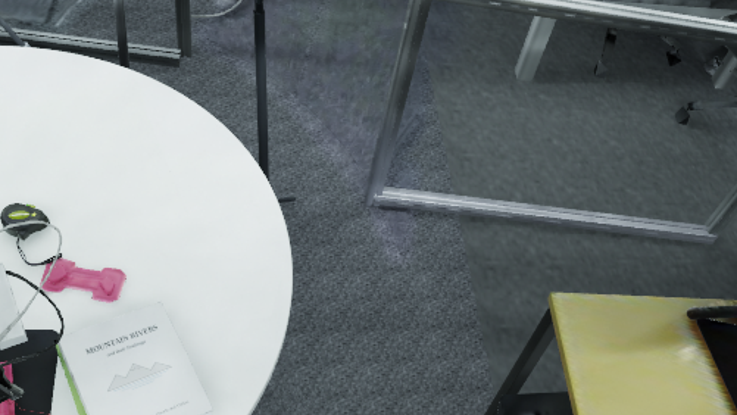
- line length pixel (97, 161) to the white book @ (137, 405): 0.61 m
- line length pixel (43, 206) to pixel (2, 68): 0.40 m
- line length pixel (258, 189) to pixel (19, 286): 0.51 m
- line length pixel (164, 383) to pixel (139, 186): 0.50 m
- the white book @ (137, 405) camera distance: 1.48 m
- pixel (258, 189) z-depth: 1.90 m
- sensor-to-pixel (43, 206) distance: 1.79 m
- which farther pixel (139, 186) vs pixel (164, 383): pixel (139, 186)
